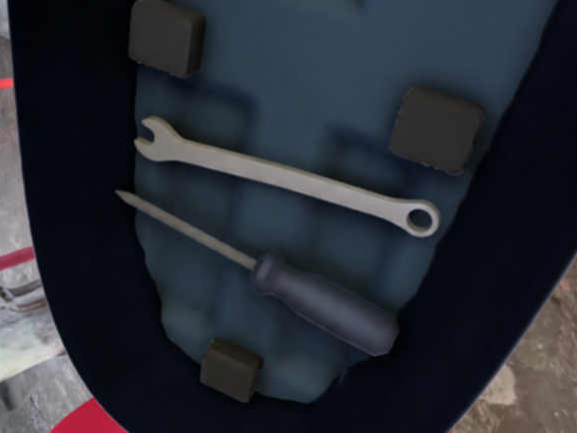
Prompt: Checking: how far is point (196, 186) from my camera right now?
Response: 13.1 in

Prompt: Checking: how far is the silver wrench located at (327, 190) from my camera right now?
Response: 11.4 in

Prompt: Checking: how far is the dark screwdriver located at (348, 319) from my camera right now?
Response: 11.6 in

